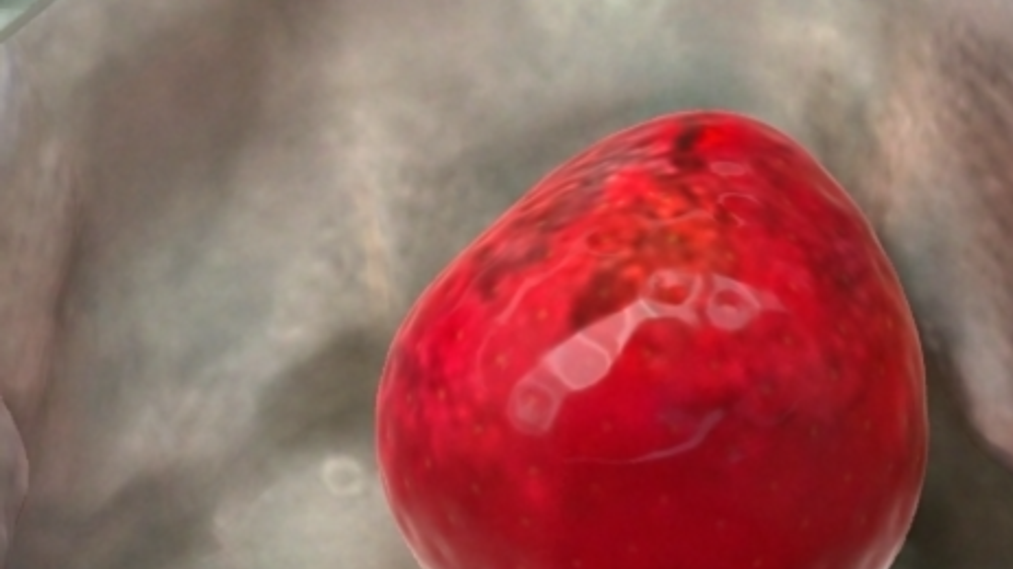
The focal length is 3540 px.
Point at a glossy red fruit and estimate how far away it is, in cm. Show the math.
Pixel: (589, 379)
Edges: (387, 355), (923, 355)
Apparent size = 923 - 387 = 536 px
Physical size ≈ 7.3 cm
Depth = focal length · physical size / apparent size = 3540 · 7.3 / 536 = 48.2 cm
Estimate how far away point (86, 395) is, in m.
0.499
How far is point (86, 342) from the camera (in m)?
0.499
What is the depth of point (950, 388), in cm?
50.2
